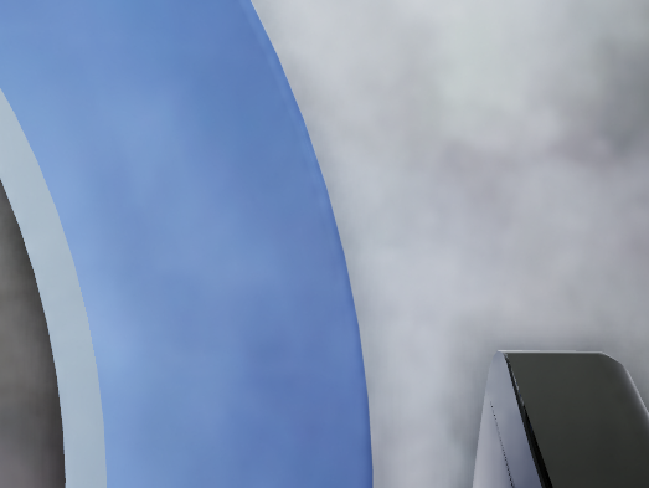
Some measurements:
What's the range from the camera to pixel (261, 80)?
Answer:
It's roughly 74 mm from the lens.
Please tell me the depth of pixel (534, 107) as seen from the camera.
Answer:
Depth: 100 mm.
Given pixel (178, 205) and pixel (353, 31), return the one closer to the camera.
Answer:
The nearer one is pixel (178, 205).
Please report the distance between the lens and pixel (627, 483).
Answer:
The depth is 67 mm.
Distance of pixel (50, 235) from the lens?
Answer:
Its depth is about 72 mm.
Give me the depth of pixel (304, 312).
Answer:
About 73 mm from the camera.
